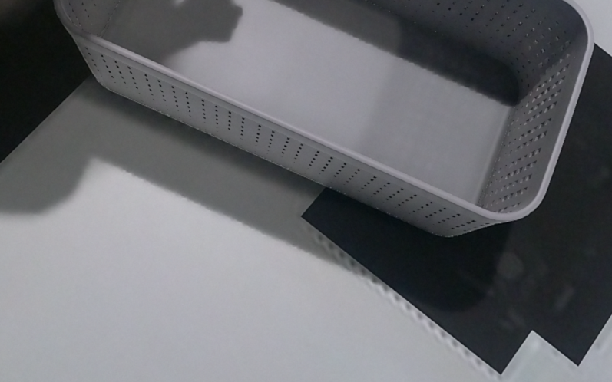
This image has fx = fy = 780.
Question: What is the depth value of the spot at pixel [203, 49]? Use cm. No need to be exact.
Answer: 30 cm

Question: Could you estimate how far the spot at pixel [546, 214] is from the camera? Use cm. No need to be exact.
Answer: 31 cm

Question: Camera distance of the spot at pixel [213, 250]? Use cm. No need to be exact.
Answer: 29 cm

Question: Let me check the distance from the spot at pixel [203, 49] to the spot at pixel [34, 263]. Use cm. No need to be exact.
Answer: 10 cm

